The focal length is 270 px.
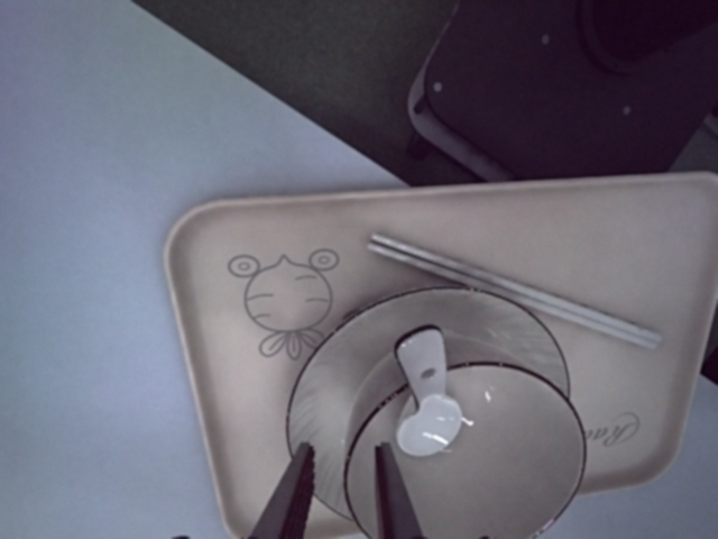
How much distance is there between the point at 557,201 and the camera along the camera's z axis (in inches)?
7.21

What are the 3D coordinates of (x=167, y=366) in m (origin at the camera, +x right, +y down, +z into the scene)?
(-0.129, 0.066, 0.183)

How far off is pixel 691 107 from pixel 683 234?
52.5 centimetres

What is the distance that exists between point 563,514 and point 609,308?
0.683ft

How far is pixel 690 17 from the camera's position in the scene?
0.35 m

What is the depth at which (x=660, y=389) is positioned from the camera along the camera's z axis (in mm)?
230

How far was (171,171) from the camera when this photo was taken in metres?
0.16

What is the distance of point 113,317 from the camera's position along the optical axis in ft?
0.56

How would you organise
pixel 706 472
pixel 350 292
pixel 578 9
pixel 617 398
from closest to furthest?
pixel 350 292 → pixel 617 398 → pixel 706 472 → pixel 578 9

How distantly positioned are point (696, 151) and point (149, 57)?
4.903 feet

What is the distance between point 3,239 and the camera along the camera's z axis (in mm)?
155

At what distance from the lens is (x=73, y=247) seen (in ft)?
0.53

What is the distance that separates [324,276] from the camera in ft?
0.58

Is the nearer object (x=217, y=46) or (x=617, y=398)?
(x=617, y=398)

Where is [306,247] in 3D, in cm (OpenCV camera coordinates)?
(-3.3, -1.4, 17.2)

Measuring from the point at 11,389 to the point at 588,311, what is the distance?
39.3 cm

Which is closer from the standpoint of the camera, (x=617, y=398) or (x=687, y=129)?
(x=617, y=398)
